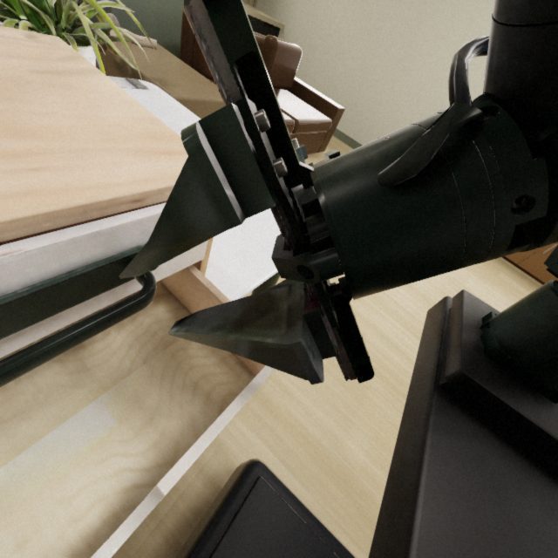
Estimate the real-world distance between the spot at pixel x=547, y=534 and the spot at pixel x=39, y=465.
33.5 centimeters
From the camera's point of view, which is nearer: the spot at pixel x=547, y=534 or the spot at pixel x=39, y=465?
The spot at pixel x=547, y=534
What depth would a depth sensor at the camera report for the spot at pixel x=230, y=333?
11.6 centimeters
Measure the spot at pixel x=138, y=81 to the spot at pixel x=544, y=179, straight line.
106.4 centimeters
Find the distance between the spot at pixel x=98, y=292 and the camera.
17.3 centimeters
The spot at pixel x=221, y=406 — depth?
25.7 centimeters
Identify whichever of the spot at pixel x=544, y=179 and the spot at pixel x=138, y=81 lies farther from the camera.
The spot at pixel x=138, y=81
